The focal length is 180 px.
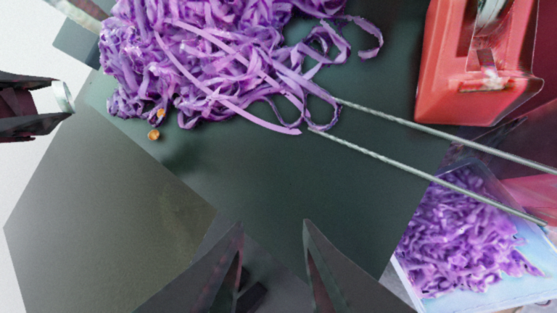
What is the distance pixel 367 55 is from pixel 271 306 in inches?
33.42

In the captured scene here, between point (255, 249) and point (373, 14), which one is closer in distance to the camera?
point (373, 14)

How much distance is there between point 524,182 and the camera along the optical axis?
0.375 meters

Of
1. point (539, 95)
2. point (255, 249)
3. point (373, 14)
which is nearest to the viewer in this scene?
point (373, 14)

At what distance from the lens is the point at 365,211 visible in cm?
20.5

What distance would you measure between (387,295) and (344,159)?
0.616 ft

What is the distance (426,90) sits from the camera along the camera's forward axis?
181 millimetres

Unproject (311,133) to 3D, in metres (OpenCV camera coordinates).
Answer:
(0.045, -0.031, 0.248)

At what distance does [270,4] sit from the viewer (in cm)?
28.7

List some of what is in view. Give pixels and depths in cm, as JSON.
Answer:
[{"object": "silver metal rods", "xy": [502, 206], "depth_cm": 16.3}, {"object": "pale tape roll", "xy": [59, 89], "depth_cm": 25.0}]

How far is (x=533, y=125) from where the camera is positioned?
425mm

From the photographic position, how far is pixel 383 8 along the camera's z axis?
0.249 meters

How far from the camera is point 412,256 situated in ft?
1.574

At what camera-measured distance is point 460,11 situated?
6.21 inches

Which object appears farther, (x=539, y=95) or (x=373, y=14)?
(x=539, y=95)

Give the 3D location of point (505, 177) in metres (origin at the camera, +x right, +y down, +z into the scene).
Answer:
(0.503, 0.046, 0.406)

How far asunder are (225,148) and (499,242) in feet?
2.058

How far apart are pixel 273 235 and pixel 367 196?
0.126 metres
